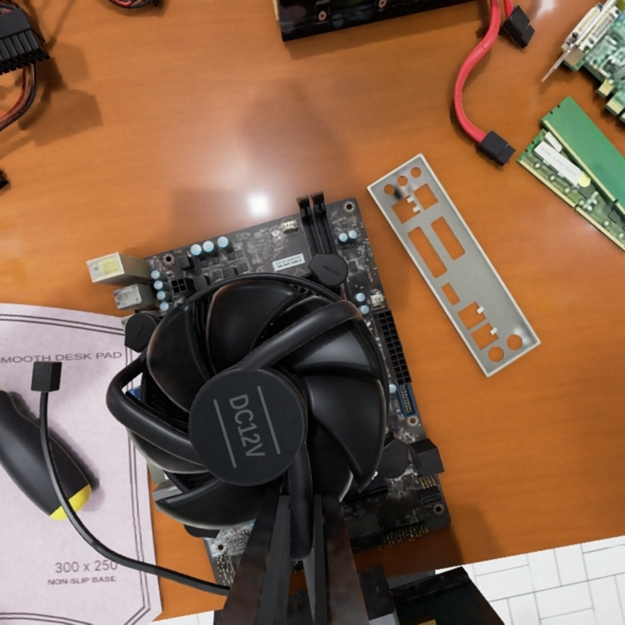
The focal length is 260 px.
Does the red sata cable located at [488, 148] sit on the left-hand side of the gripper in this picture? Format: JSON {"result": false}
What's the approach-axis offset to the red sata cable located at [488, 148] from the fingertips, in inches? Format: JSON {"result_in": 4.2}
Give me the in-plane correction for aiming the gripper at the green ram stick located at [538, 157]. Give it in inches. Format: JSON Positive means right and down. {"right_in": 6.5, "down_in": -7.0}
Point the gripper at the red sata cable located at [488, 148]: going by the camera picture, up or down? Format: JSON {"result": "up"}
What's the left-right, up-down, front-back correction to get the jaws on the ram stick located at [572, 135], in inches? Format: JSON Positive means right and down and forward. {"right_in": 7.4, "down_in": -7.5, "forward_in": 4.3}
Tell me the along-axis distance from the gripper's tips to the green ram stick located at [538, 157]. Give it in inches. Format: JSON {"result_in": 4.4}
